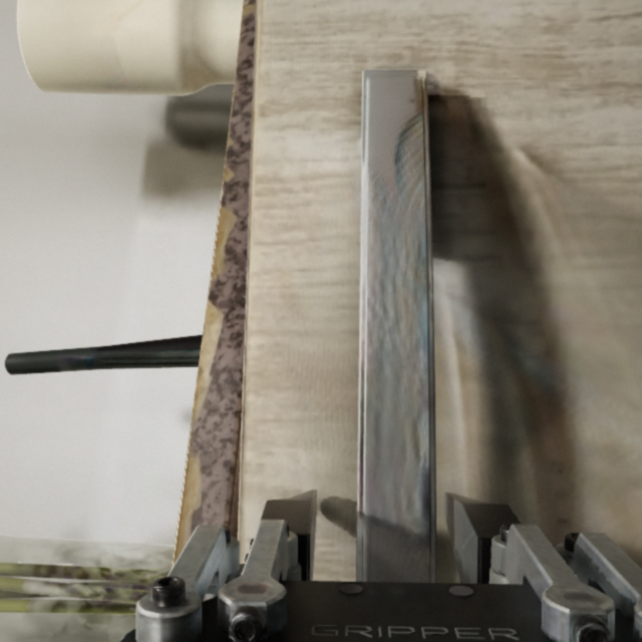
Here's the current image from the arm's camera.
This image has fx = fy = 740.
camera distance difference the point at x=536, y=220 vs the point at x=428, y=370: 3.7 cm
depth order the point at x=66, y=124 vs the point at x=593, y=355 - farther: the point at x=66, y=124
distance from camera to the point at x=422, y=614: 12.5 cm
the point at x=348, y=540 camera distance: 22.8 cm
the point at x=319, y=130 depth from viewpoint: 26.2 cm
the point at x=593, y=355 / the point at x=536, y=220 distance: 4.9 cm
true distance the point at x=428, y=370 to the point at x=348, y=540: 6.0 cm
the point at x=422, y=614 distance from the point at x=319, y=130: 18.1 cm
